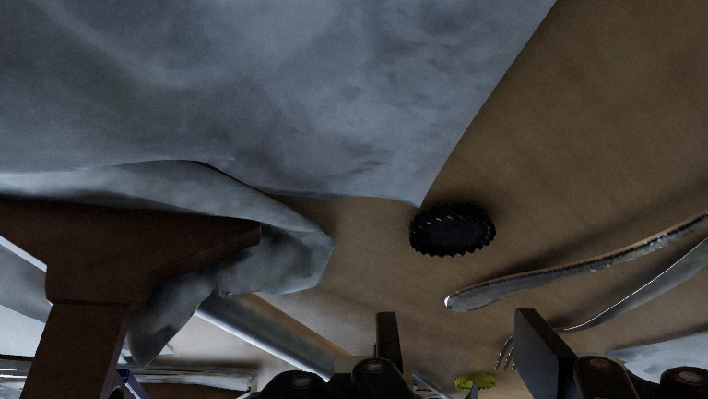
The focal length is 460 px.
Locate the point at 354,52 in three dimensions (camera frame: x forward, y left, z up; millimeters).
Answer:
(107, 0, 34)

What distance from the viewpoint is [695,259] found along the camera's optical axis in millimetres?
197

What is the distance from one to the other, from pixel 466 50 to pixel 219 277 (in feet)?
0.39

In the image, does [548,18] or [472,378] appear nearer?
[548,18]

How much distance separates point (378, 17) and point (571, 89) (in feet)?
0.19

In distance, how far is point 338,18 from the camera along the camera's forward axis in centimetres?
10.1

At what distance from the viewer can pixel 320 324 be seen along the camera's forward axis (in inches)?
10.70

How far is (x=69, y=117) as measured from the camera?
0.307 feet

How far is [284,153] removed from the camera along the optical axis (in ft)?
0.43

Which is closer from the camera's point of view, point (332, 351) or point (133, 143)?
point (133, 143)

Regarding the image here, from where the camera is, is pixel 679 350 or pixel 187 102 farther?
pixel 679 350

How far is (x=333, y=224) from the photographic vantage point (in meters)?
0.18

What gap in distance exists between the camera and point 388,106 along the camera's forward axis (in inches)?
4.77

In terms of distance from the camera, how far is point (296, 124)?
12.6cm

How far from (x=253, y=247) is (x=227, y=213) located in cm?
2.9

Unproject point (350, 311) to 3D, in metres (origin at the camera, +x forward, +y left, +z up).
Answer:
(0.255, 0.002, -0.062)

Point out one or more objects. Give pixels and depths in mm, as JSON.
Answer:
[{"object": "yellow disc", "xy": [467, 381], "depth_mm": 373}, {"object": "silver fork", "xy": [680, 268], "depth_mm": 201}, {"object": "dark disc", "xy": [454, 237], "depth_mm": 178}]
